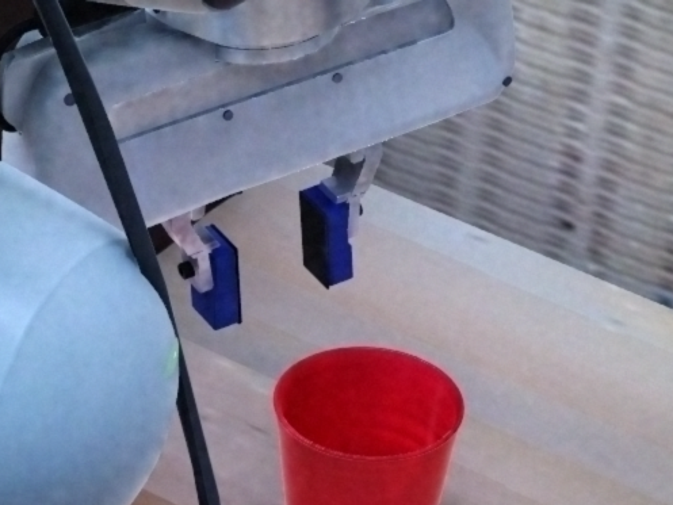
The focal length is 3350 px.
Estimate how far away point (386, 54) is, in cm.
122.1
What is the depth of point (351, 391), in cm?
137.5
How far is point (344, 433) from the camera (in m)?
1.384
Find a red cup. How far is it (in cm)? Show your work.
Position in the image: (367, 477)
Edge pixels: (281, 473), (446, 473)
Span in the image = 446 − 281 = 165 px
True span ≈ 6.6 cm
Distance = focal length × true span / span in the image = 3350 × 6.6 / 165 = 134.0 cm
